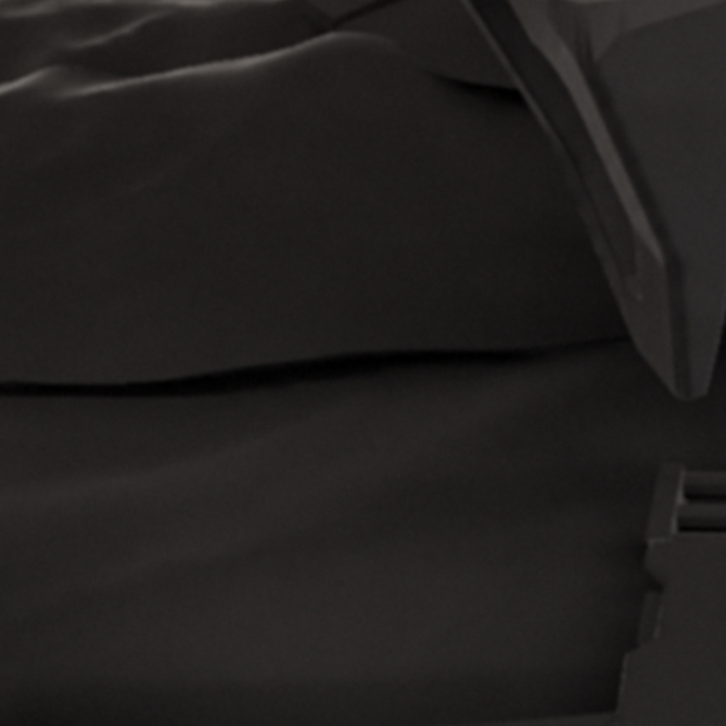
the spot at <206, 95> camera range: 34.9 cm
Distance (the spot at <206, 95>, the spot at <379, 514>): 12.8 cm
lens-to-spot at <528, 493> distance: 24.9 cm
depth at the spot at <379, 514>: 25.1 cm
the spot at <528, 493>–the spot at <192, 709> distance: 5.7 cm
lens-to-spot at <360, 272> distance: 30.5 cm
shallower of the spot at <192, 709> and the spot at <484, 158>: the spot at <192, 709>
measured depth of the spot at <439, 235>: 30.8 cm
